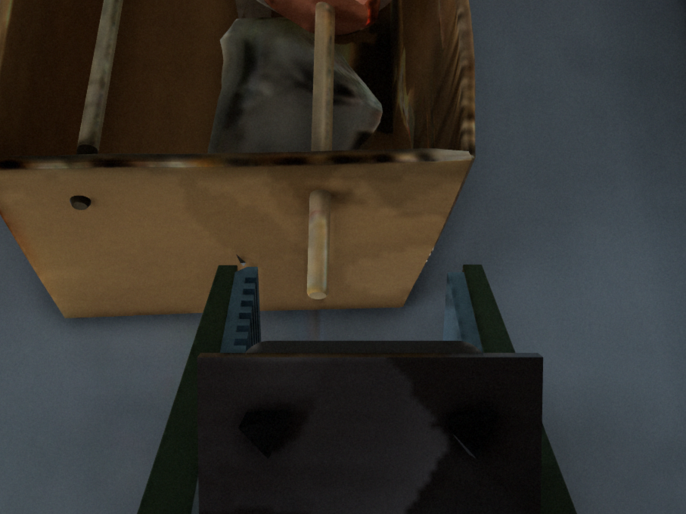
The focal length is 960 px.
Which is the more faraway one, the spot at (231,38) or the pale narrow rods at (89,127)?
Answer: spot at (231,38)
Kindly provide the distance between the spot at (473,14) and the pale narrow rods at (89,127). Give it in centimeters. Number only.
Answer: 15
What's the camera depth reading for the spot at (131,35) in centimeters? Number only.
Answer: 30
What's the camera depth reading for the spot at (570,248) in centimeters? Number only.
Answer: 28
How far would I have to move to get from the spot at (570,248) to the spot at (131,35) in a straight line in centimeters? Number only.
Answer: 15
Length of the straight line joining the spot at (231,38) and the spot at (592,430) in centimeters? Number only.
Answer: 14
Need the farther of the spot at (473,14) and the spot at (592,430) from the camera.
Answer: spot at (473,14)
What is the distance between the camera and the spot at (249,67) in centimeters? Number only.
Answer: 26
